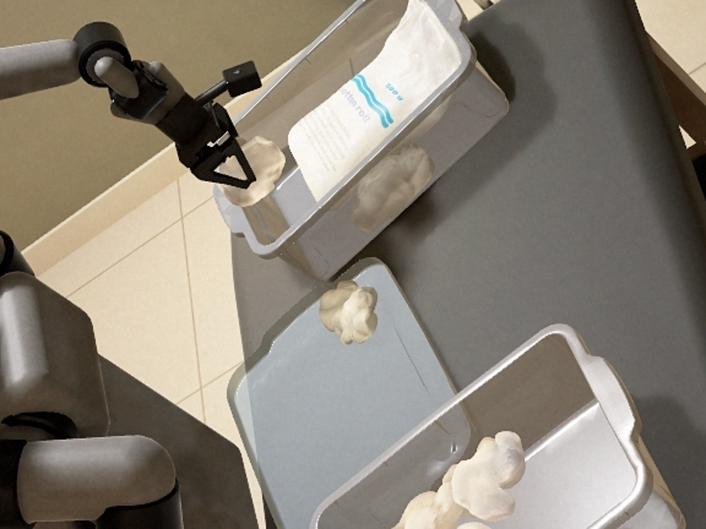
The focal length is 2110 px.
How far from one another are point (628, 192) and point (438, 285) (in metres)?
0.276

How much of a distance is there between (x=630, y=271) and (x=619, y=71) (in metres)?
0.311

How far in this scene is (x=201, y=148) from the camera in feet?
8.731

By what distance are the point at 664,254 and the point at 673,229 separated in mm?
35

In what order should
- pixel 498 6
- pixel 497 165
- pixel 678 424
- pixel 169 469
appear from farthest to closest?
1. pixel 498 6
2. pixel 497 165
3. pixel 678 424
4. pixel 169 469

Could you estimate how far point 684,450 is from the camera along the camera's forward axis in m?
2.234

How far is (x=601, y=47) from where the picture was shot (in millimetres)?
2640

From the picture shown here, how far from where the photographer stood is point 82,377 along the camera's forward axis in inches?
86.97

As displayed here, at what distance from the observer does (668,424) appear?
2265 mm

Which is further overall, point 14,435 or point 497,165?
point 497,165

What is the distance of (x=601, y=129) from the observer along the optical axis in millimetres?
2562

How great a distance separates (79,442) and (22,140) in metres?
2.393

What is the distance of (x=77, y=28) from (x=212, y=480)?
202.5 centimetres

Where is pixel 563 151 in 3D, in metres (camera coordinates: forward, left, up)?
(2.586, -0.257, 0.139)

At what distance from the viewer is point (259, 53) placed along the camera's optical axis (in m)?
4.345

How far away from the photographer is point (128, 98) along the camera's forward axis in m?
2.515

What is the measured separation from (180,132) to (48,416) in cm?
54.5

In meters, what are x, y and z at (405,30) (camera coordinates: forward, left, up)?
(2.758, -0.068, 0.307)

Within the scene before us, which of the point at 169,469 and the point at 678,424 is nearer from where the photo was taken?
the point at 169,469

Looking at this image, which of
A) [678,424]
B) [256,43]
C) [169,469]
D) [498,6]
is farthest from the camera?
[256,43]

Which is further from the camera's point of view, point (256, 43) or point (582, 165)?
point (256, 43)

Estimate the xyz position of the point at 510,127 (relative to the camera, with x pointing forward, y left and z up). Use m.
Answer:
(2.669, -0.199, 0.173)

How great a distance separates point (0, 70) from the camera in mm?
2479
